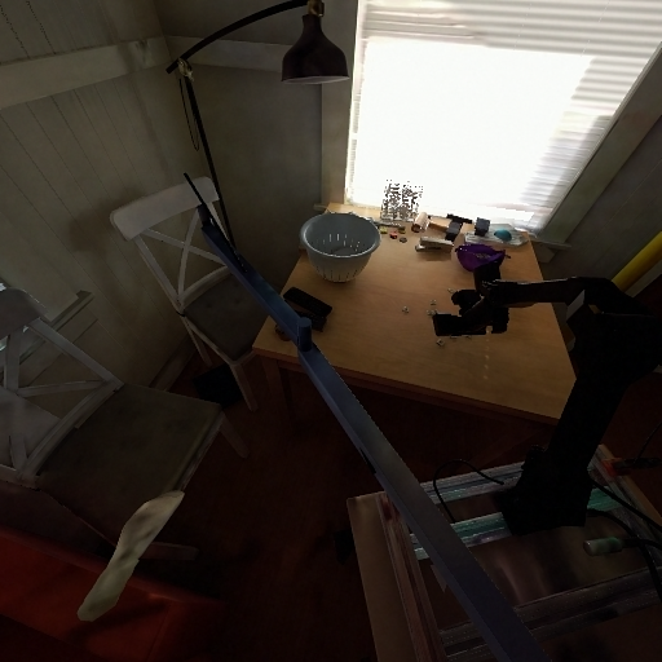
Comparing how far the colander at (322,261) and the stapler at (433,246) are from the camera, the nearer is the colander.
The segment joining the stapler at (433,246) and the spot at pixel (625,451) has a length of 141.0 cm.
From where the picture was taken, the spot at pixel (233,482) is about 126.0 cm away.
From where the picture was taken, the floor lamp at (326,57) is about 77.7 cm away.
In this image, the depth of the black elongated box at (305,301) is roughly 90.8 cm.
Looking at the spot at pixel (625,451) and the spot at pixel (322,595), what sits nearer the lens is the spot at pixel (322,595).
Between the black elongated box at (305,301) and the colander at (322,261), the distance is 13.6 cm.
The spot at pixel (379,379) and the white chair at (151,455) sit about 71.7 cm from each other.
